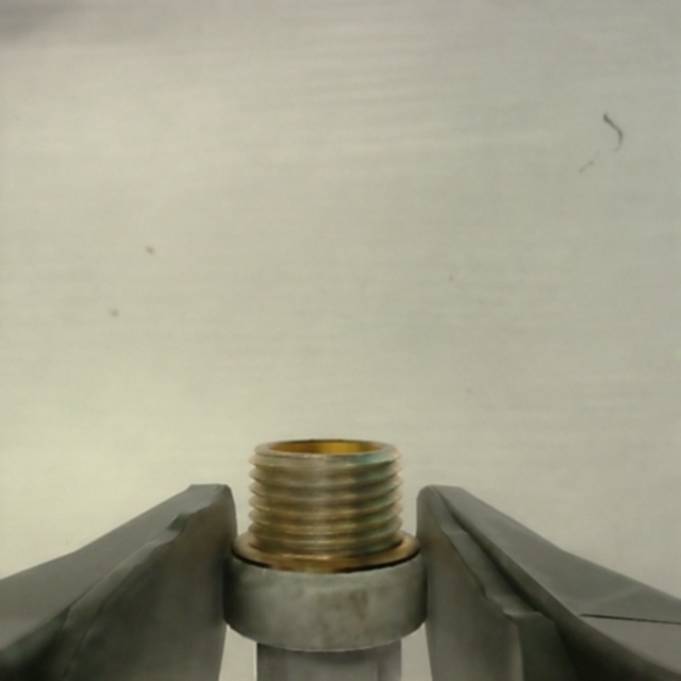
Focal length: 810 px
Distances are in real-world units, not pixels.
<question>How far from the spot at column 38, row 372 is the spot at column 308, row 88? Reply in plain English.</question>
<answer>I'd say 11.3 cm.</answer>
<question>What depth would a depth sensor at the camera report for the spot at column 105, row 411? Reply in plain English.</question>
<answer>Estimated at 23.3 cm.</answer>
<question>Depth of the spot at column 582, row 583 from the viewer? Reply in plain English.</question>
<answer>Its depth is about 6.2 cm.</answer>
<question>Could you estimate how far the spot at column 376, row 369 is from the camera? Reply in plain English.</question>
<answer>Maybe 23.3 cm.</answer>
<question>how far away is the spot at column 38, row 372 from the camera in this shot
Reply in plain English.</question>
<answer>Roughly 23.4 cm.</answer>
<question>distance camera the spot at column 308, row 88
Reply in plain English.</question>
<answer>23.5 cm.</answer>
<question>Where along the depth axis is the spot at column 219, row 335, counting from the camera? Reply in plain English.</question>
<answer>About 23.4 cm.</answer>
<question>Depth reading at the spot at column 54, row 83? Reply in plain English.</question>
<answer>Close to 23.5 cm.</answer>
